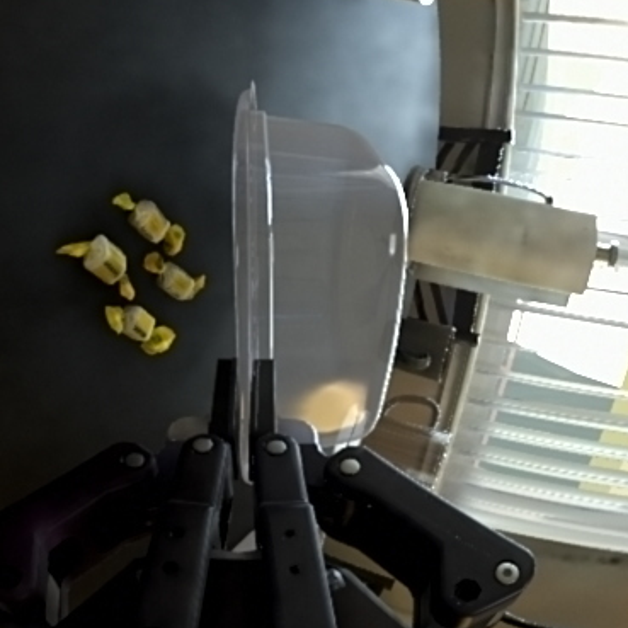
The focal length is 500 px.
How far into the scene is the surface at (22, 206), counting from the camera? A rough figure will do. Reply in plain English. The depth is 0.17 m.
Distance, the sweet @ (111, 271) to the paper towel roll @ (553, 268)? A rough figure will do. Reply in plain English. ~0.60 m
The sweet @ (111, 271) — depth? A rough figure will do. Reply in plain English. The camera is 0.22 m from the sweet @ (111, 271).
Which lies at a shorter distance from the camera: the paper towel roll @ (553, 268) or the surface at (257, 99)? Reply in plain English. That's the surface at (257, 99).
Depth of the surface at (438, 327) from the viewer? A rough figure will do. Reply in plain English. 0.77 m or so.
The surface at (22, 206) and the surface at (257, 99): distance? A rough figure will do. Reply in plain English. Close to 0.18 m.
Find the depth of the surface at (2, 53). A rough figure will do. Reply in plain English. It's about 0.14 m away.
